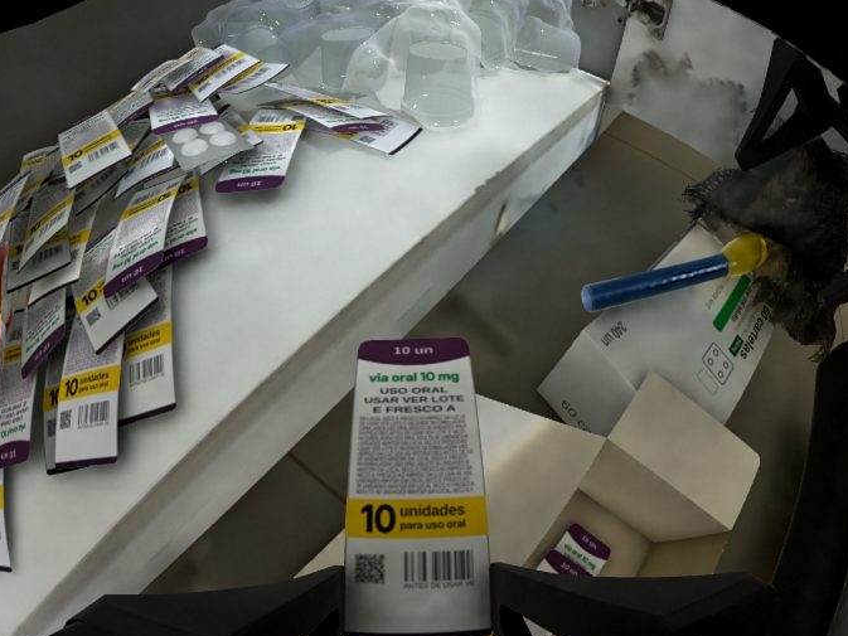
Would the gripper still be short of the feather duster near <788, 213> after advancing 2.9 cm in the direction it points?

yep

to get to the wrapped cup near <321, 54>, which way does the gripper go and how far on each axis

left 5.6 cm / up 26.2 cm / forward 9.2 cm

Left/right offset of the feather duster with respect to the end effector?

right 27.7 cm

